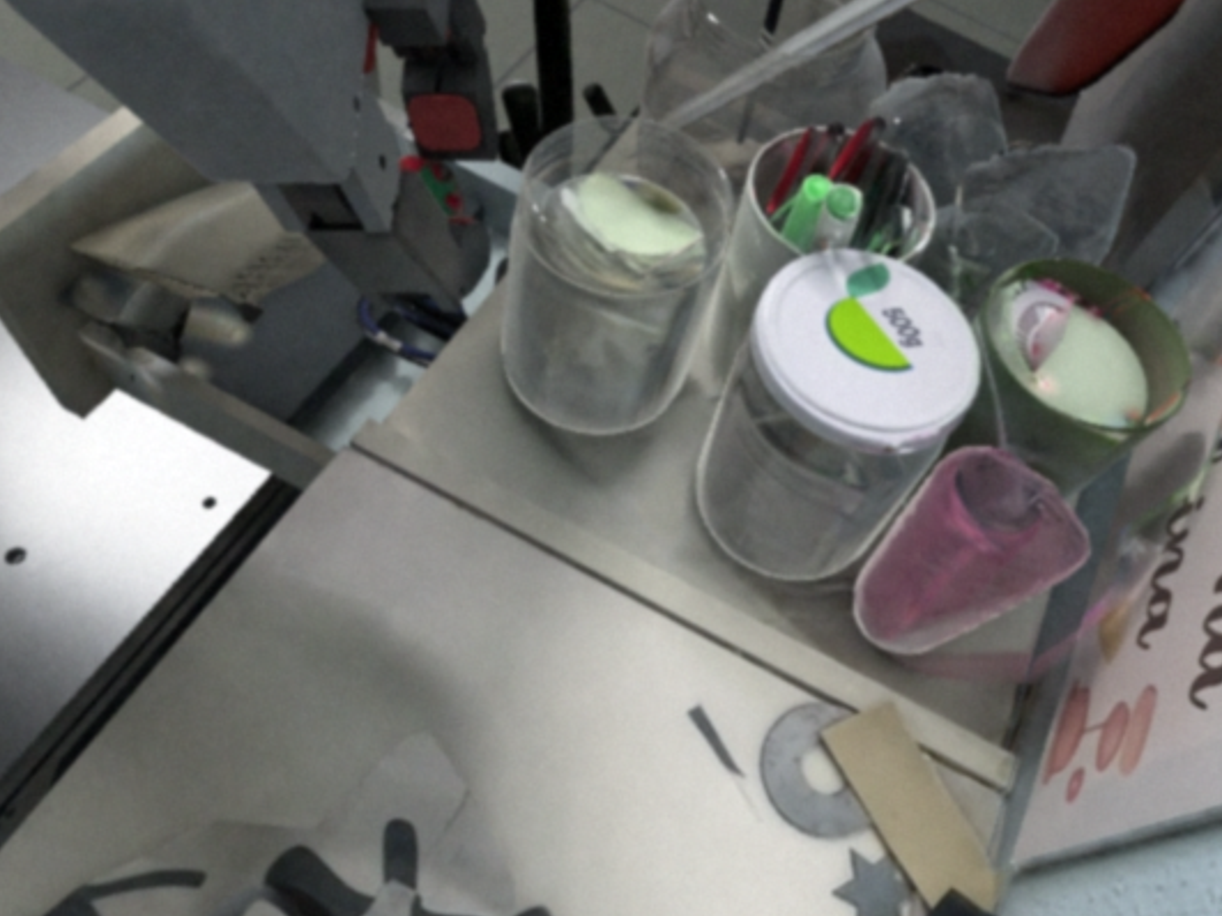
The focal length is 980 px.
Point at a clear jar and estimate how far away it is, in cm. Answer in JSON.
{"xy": [562, 327], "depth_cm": 38.2}
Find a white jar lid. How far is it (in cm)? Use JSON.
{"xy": [818, 323], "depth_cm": 34.5}
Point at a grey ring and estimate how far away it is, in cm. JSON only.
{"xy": [802, 804], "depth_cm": 36.9}
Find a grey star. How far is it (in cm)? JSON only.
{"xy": [871, 896], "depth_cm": 35.8}
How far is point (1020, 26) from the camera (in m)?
1.952
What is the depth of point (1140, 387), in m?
0.381
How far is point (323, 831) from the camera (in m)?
0.332
